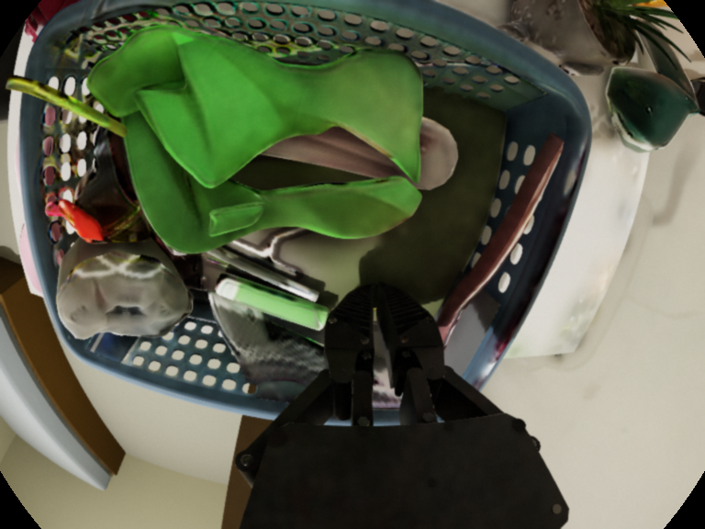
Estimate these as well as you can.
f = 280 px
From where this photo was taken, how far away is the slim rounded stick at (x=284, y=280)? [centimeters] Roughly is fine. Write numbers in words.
Seventeen centimetres.

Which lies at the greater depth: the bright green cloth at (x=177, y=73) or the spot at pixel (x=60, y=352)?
The spot at pixel (x=60, y=352).

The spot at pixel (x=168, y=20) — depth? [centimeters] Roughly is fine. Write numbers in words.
Seven centimetres.

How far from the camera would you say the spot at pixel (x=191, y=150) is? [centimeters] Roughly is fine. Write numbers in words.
Eight centimetres.

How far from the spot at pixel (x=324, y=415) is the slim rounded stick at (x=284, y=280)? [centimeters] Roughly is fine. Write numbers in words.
Nine centimetres.

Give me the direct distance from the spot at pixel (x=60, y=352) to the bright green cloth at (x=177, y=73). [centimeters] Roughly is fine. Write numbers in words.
Two hundred centimetres.

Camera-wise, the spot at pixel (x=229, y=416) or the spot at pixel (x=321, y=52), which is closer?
The spot at pixel (x=321, y=52).

